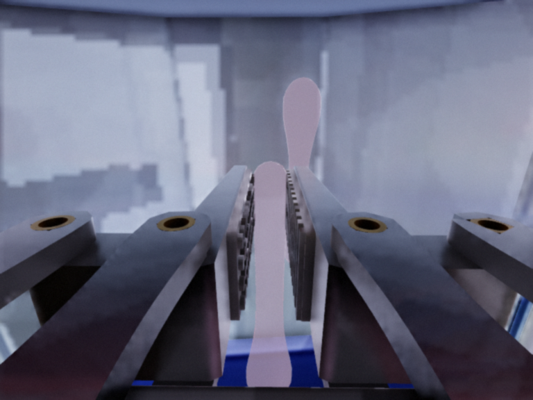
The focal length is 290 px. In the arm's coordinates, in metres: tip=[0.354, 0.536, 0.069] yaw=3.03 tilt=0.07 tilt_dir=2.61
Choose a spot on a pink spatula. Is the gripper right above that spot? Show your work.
Pink spatula: at (300, 103)
Spot straight below the gripper: (261, 154)
Gap right in the image ≈ 0.023 m
Gap up in the image ≈ 0.030 m
Image right, in the arm's axes = (cos(yaw), sin(yaw)) = (cos(3.03), sin(3.03)) = (-0.994, 0.111)
Image up, in the arm's axes = (-sin(yaw), cos(yaw)) = (-0.111, -0.994)
Move = gap right × image right + gap up × image up = 0.023 × (-0.994, 0.111) + 0.030 × (-0.111, -0.994) = (-0.026, -0.027) m
Goal = tip + move = (0.354, 0.536) + (-0.026, -0.027) = (0.328, 0.509) m
Distance to move = √((-0.026)² + (-0.027)²) = 0.037 m
Lined up (within 0.02 m)? 0.037 ≥ 0.02, so no
